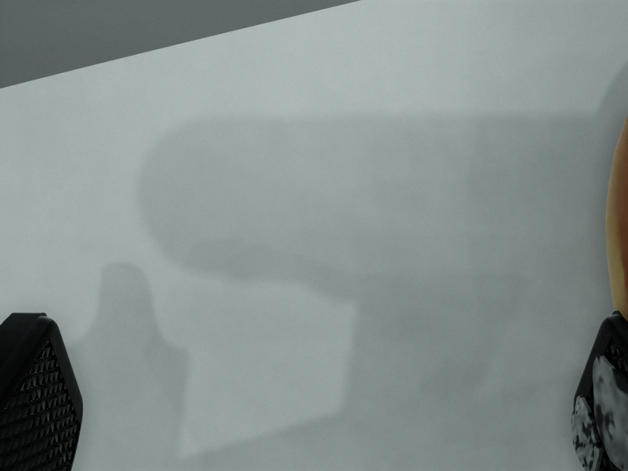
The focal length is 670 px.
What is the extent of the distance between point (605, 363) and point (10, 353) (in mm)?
76

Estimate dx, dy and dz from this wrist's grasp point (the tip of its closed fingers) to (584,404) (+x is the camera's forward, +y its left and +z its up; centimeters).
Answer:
(-0.2, -3.6, -0.6)

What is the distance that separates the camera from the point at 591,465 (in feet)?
0.307

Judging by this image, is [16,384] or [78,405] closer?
[16,384]

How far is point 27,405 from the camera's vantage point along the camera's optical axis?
8.3 centimetres

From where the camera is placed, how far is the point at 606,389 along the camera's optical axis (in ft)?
0.289

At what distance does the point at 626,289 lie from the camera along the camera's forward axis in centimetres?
8.6

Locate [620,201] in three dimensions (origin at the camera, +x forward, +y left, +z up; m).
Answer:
(0.088, -0.040, 0.004)

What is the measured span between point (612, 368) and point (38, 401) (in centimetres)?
7.4

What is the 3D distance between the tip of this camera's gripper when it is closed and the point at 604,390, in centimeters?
3.7

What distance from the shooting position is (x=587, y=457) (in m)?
0.095

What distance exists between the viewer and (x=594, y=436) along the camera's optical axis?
92 mm

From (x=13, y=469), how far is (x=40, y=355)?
1.4 cm

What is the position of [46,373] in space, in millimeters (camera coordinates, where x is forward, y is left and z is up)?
(88, 35, -18)

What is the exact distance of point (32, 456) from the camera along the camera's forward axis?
0.277 feet

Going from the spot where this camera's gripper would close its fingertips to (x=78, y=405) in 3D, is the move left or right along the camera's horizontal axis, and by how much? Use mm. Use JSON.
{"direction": "left", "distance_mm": 37}

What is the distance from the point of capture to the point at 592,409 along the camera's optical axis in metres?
0.095

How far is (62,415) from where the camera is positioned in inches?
3.70

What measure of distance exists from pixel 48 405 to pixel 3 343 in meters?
0.011

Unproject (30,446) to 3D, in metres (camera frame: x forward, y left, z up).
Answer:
(0.084, 0.036, -0.026)

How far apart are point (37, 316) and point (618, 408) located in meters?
0.077

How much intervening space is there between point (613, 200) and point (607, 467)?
1.43 inches
